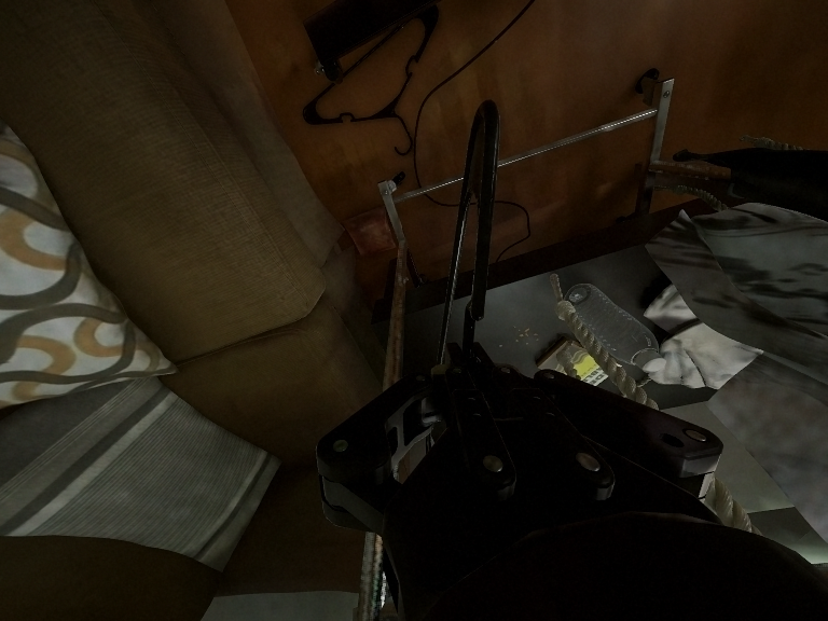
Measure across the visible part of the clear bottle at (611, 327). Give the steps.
Real span ≈ 16.3 cm
Edge pixels: (567, 292), (641, 351)
Apparent span = √((641 − 567)² + (351 − 292)²) = 95 px
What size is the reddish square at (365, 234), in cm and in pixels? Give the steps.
Real span ≈ 12.8 cm
Edge pixels: (353, 239), (389, 226)
Apparent span = √((389 − 353)² + (239 − 226)²) = 38 px
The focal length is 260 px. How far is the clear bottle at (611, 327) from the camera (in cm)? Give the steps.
Distance = focal length × real span ÷ apparent span = 260 × 16.3 ÷ 95 = 44.6 cm
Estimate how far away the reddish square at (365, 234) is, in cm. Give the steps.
Distance = focal length × real span ÷ apparent span = 260 × 12.8 ÷ 38 = 87.6 cm
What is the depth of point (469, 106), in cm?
70.1
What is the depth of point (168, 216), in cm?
38.8
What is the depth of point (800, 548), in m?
0.657
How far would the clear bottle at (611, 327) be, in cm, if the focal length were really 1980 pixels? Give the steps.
Distance = focal length × real span ÷ apparent span = 1980 × 16.3 ÷ 95 = 339.7 cm
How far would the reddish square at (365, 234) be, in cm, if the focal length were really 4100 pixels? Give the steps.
Distance = focal length × real span ÷ apparent span = 4100 × 12.8 ÷ 38 = 1381.1 cm
